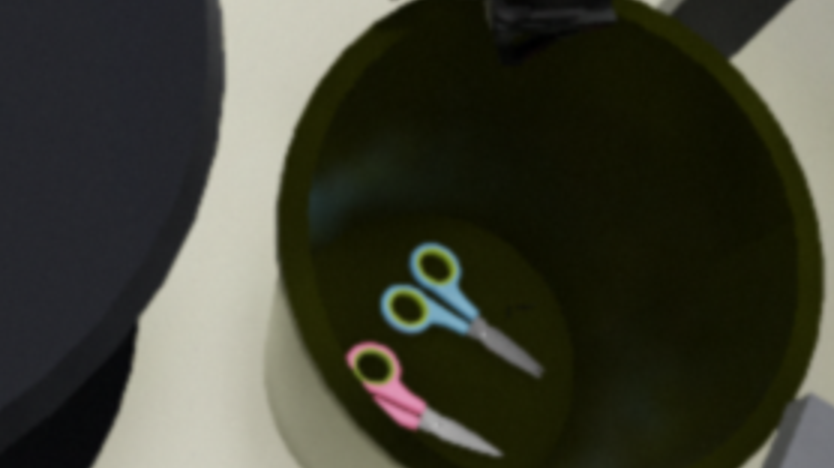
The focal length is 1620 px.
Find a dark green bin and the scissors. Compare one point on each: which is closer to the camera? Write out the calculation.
Dark green bin: at (697, 190), depth ≈ 96.9 cm
Scissors: at (445, 433), depth ≈ 107.6 cm
Depths: 96.9 < 107.6
Closer: dark green bin
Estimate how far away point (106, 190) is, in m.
0.633
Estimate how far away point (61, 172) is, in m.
0.629
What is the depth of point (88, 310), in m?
0.614
